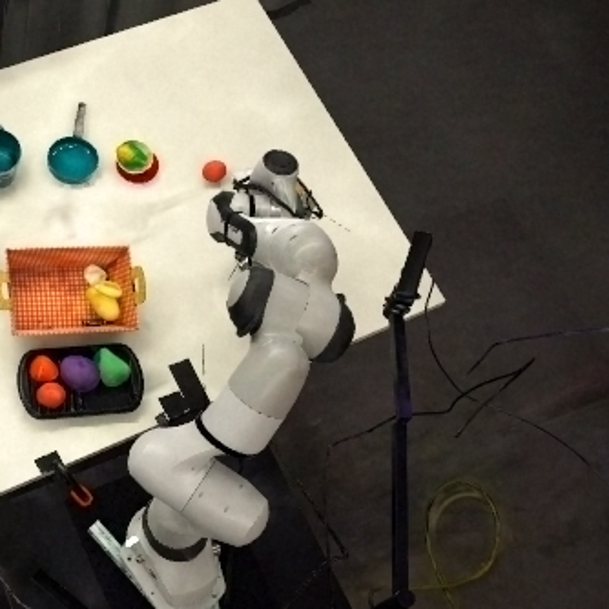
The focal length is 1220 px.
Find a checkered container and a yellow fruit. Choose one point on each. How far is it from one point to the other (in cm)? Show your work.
Checkered container: at (33, 294), depth ≈ 251.9 cm
Yellow fruit: at (101, 303), depth ≈ 249.3 cm
Difference in the image plane ≈ 14.2 cm
Depth difference = 251.9 - 249.3 = 2.6 cm
Straight-line distance = sqrt(difference in the image plane^2 + depth difference^2) = sqrt(14.2^2 + 2.6^2) = 14.4 cm
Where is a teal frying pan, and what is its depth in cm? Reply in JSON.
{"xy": [73, 163], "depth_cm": 271.5}
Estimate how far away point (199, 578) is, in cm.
224.0
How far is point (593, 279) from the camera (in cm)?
373.3
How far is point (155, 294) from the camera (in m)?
2.615
